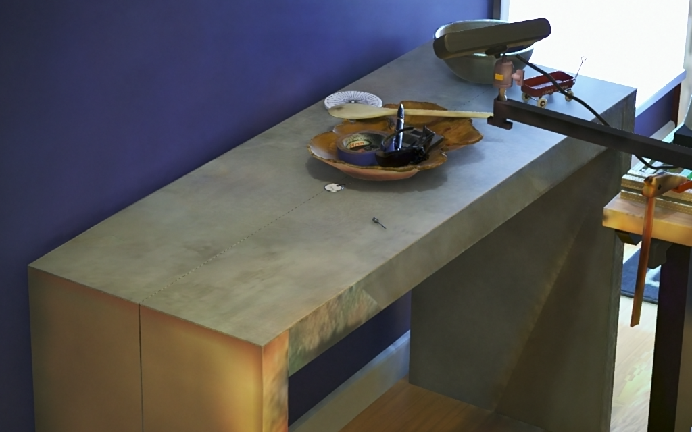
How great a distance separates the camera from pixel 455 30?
3.932m

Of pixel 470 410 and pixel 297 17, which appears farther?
pixel 470 410

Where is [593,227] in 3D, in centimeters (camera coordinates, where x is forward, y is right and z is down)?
(395.5, 47.1, 2.1)

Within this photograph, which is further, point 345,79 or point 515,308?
point 515,308

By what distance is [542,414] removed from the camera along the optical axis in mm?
4188

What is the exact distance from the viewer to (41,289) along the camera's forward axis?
315.8cm

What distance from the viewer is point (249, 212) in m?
3.338

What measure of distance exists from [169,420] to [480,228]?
65.3cm

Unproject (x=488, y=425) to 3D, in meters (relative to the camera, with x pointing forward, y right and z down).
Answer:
(4.208, 0.288, 0.424)

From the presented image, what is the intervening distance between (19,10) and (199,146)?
1.898 ft

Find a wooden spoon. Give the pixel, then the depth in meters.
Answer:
(347, 110), 3.602 meters

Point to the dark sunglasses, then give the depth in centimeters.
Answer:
(385,160), 340.0 centimeters

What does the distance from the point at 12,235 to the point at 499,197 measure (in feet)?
2.757

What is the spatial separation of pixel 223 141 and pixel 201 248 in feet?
1.251

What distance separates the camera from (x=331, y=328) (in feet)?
10.160

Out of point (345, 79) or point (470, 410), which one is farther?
point (470, 410)

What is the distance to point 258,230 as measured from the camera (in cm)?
327.8

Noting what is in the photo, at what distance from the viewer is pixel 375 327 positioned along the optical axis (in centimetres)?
423.9

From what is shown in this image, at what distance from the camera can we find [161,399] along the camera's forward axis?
3.098 metres
